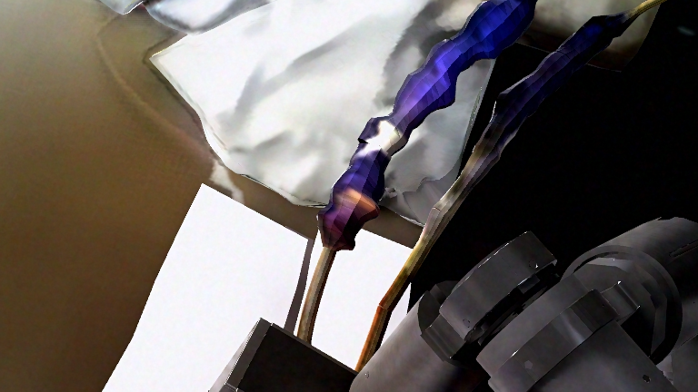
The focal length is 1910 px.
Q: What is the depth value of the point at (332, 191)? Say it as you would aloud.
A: One thousand seventy-nine millimetres.
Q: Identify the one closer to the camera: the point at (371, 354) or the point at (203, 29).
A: The point at (371, 354).
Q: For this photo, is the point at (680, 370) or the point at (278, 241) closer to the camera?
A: The point at (680, 370).
